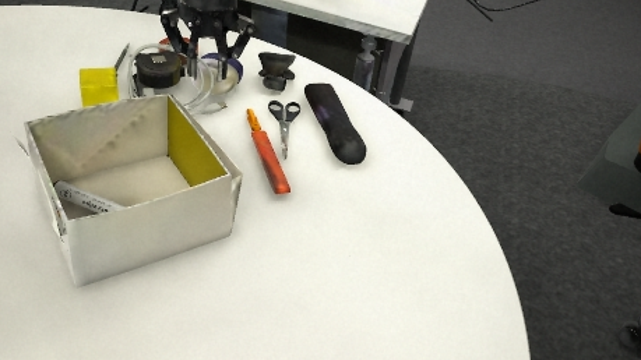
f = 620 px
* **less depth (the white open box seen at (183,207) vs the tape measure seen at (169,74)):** white open box
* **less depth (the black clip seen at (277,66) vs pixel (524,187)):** black clip seen at (277,66)
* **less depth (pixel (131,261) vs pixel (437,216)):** pixel (131,261)
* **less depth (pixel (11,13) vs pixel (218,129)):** pixel (218,129)
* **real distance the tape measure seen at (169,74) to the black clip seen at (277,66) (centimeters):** 17
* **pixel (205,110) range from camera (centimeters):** 93
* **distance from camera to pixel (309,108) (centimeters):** 99
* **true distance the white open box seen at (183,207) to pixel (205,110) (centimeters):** 29
